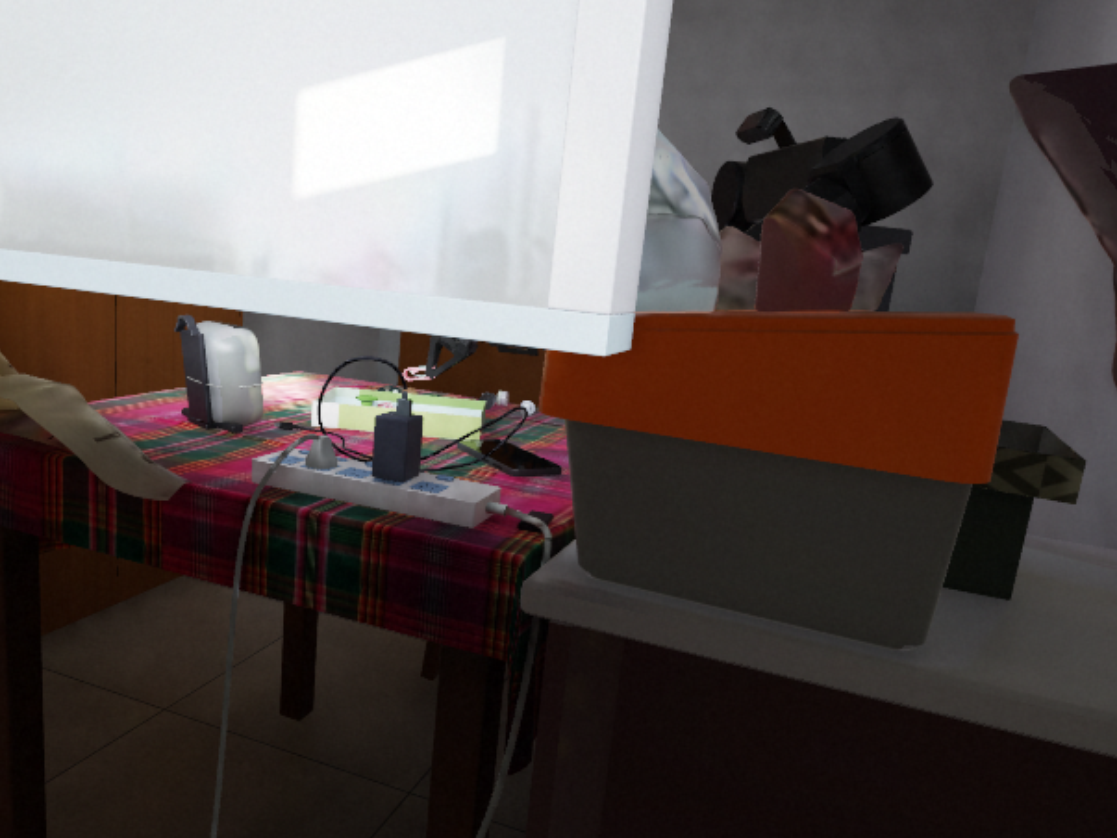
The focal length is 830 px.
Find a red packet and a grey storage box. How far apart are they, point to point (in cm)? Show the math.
Red packet: pixel (815, 238), depth: about 67.3 cm
Grey storage box: pixel (851, 544), depth: about 60.9 cm
Gap across the image: about 24.1 cm
Depth gap = 67.3 - 60.9 = 6.4 cm
Distance = sqrt(gap across the image^2 + depth gap^2) = sqrt(24.1^2 + 6.4^2) = 24.9 cm
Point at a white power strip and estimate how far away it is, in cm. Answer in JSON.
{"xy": [332, 484], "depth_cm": 86.5}
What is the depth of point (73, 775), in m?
1.55
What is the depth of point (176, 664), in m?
1.99
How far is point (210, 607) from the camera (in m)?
2.32
